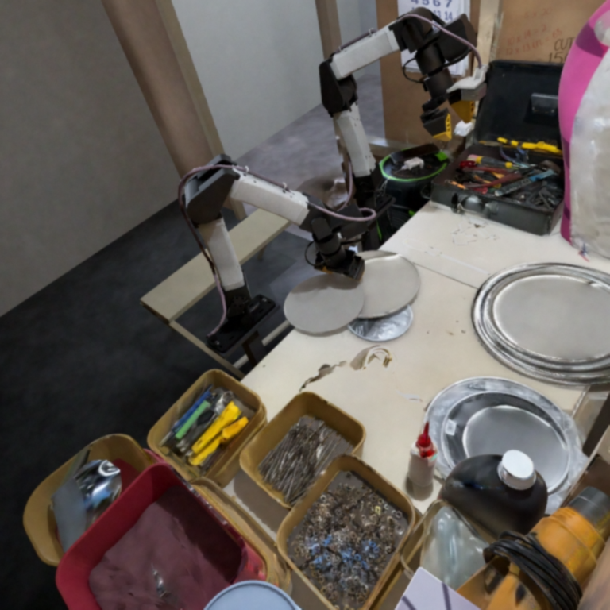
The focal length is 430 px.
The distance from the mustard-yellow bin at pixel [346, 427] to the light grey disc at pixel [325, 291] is 40.9 centimetres.
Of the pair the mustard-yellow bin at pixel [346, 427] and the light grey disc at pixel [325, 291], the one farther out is the light grey disc.
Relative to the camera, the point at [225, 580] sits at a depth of 51.1 centimetres.
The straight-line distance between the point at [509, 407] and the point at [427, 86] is 73.6 centimetres.
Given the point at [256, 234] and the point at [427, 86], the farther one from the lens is the point at [256, 234].
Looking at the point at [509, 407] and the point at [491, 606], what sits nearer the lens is the point at [491, 606].
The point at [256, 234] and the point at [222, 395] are 123.4 centimetres apart.
